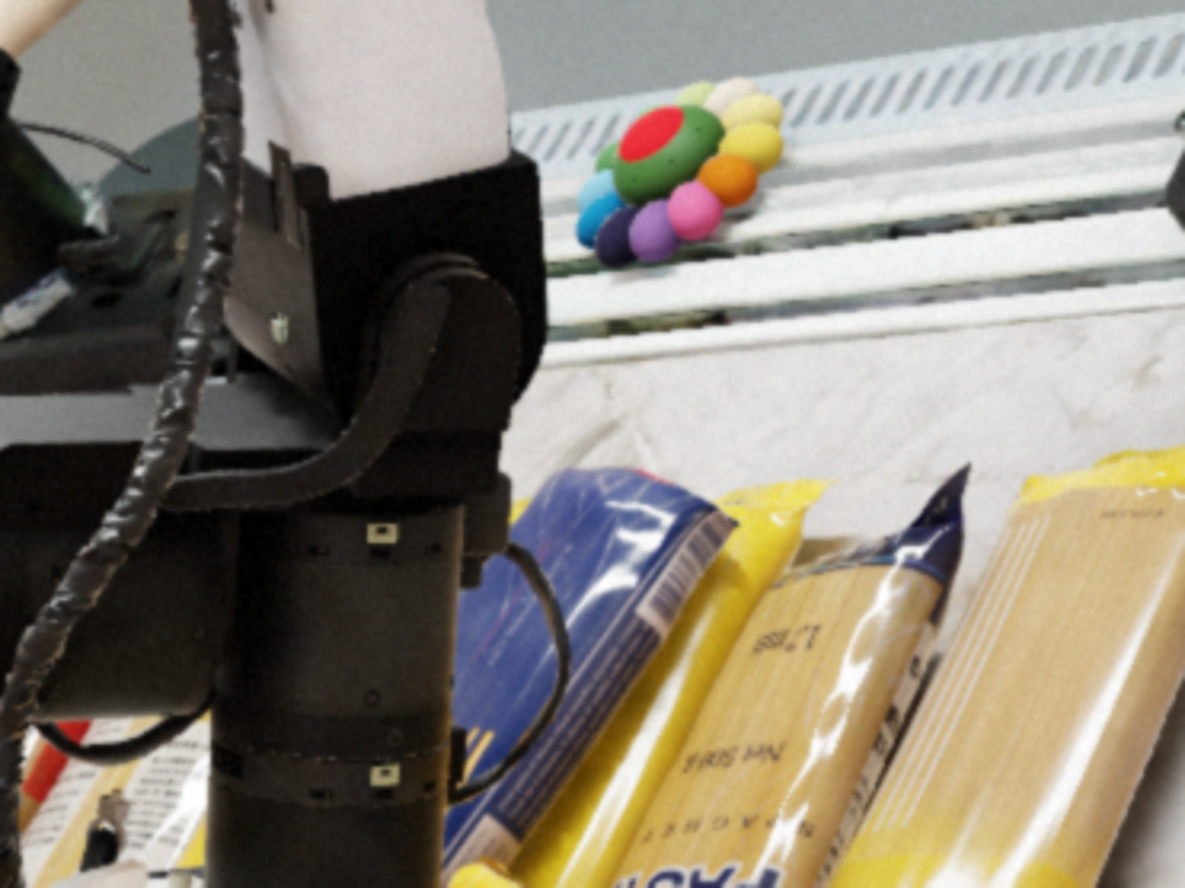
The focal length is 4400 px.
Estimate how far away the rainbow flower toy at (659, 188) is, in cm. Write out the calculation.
True size ≈ 7.7 cm
Edge pixels: (594, 254), (760, 89)
Size in the image = sqrt((760 - 594)^2 + (254 - 89)^2) = 234 px
Distance = focal length * true size / size in the image = 4400 * 7.7 / 234 = 144.8 cm
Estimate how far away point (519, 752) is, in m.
1.065
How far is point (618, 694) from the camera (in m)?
1.172
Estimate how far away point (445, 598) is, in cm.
103.1
